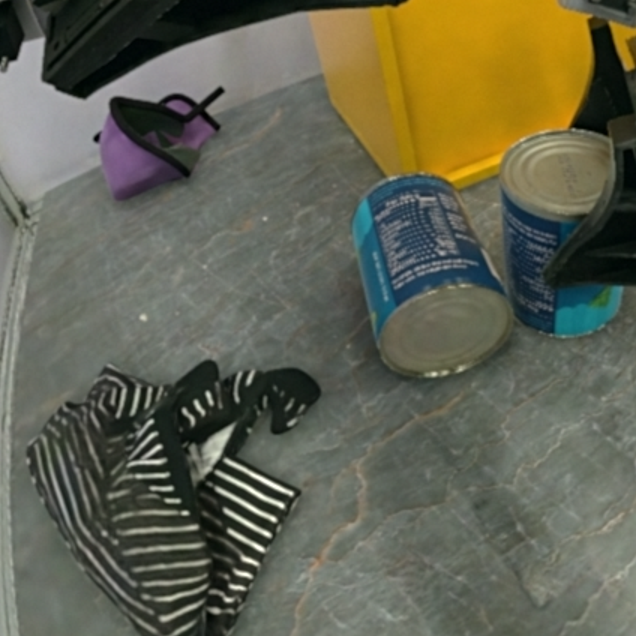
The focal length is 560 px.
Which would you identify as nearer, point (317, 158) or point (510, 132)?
point (510, 132)

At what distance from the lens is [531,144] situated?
1.042 ft

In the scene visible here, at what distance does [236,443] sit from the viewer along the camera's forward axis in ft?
1.180

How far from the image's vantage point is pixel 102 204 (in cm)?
63.1

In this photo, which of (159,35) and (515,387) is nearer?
(159,35)

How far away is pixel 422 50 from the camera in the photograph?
1.252ft

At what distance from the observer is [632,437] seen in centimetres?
29.0

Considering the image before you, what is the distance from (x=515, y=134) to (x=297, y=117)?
0.916 feet

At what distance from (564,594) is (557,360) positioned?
0.153 metres

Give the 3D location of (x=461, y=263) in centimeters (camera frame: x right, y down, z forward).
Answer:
(8.1, -3.1, 30.7)

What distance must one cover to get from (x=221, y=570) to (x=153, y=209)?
406mm

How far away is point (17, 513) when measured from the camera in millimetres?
380

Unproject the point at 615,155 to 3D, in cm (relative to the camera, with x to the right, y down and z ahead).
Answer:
(12.2, -6.7, 20.0)

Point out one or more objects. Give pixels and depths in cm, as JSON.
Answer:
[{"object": "blue can", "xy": [429, 272], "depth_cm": 30.5}]

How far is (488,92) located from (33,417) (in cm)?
47.6

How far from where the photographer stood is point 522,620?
249mm

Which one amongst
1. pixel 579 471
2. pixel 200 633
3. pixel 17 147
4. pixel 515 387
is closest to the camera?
pixel 200 633

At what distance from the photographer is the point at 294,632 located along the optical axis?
0.280m
